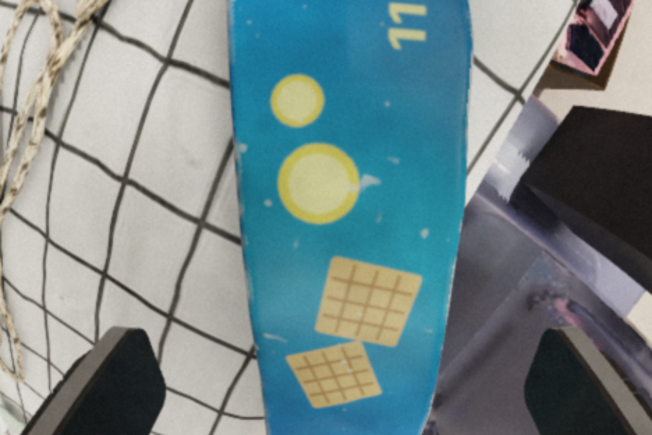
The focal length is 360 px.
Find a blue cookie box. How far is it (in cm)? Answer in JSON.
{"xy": [375, 103], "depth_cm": 6.2}
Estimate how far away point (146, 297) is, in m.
0.137
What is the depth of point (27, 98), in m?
0.093
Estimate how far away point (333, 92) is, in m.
0.061
